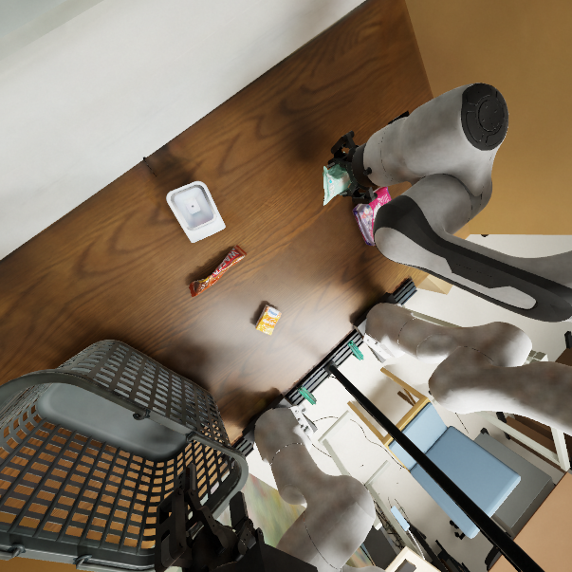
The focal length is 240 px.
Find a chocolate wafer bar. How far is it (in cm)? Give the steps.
Location: (213, 277)
Edges: (190, 293), (242, 250)
Apparent size = √((242 − 190)² + (293 − 250)²) = 67 px
True size ≈ 17.2 cm
Depth = focal length × true size ÷ apparent size = 240 × 17.2 ÷ 67 = 61.6 cm
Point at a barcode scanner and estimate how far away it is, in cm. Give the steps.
Location: (207, 216)
Edges: (177, 219), (214, 201)
Apparent size = √((214 − 177)² + (219 − 201)²) = 41 px
True size ≈ 8.9 cm
Depth = focal length × true size ÷ apparent size = 240 × 8.9 ÷ 41 = 52.1 cm
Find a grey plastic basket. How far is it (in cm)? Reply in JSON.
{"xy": [121, 412], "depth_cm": 62.6}
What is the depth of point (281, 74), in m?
0.60
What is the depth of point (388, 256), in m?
0.38
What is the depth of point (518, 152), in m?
0.70
